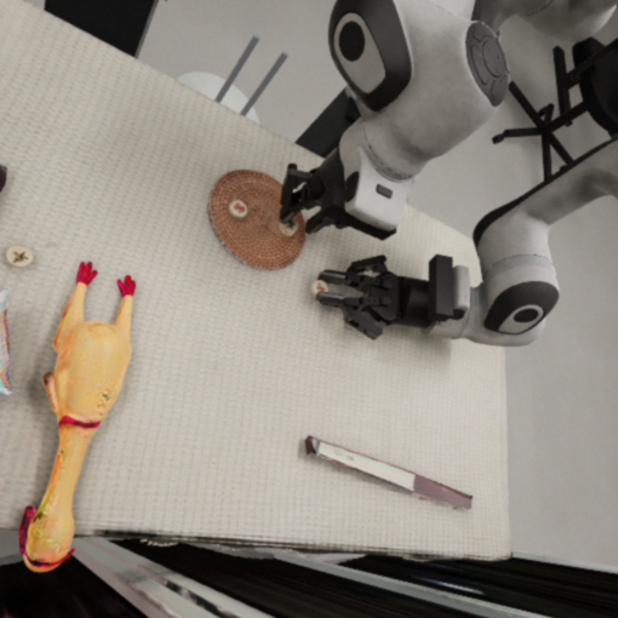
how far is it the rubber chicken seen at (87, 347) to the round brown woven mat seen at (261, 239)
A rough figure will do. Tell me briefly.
About 30 centimeters, straight-line.

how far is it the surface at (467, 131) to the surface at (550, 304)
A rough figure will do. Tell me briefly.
About 30 centimeters, straight-line.

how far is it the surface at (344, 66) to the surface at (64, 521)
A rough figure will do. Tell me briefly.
About 52 centimeters, straight-line.

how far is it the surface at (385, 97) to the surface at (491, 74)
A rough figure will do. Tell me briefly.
About 10 centimeters, straight-line.

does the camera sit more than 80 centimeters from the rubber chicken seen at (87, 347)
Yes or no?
No.

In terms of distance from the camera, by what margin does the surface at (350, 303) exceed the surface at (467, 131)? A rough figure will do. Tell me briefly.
About 24 centimeters.

